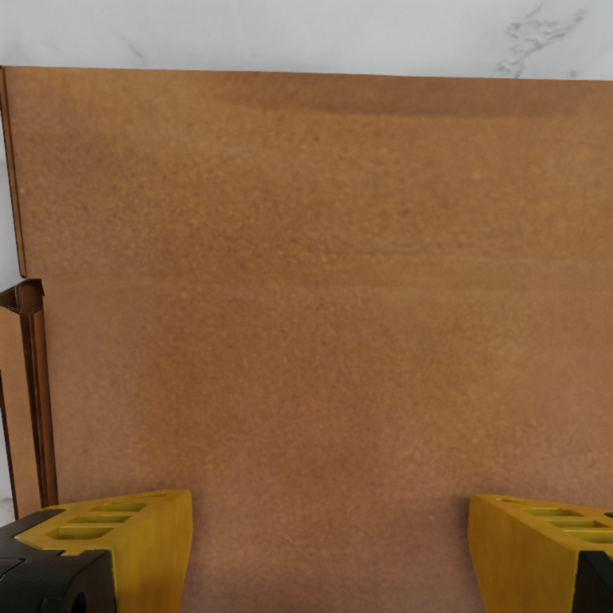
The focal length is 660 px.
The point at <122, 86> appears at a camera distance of 14.8 centimeters.
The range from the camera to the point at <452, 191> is 15.5 centimeters.
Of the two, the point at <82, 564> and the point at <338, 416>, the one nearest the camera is the point at <82, 564>.
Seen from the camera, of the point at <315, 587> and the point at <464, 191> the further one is the point at <315, 587>.
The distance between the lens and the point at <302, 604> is 18.6 centimeters.
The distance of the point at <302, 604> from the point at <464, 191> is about 12.1 centimeters.
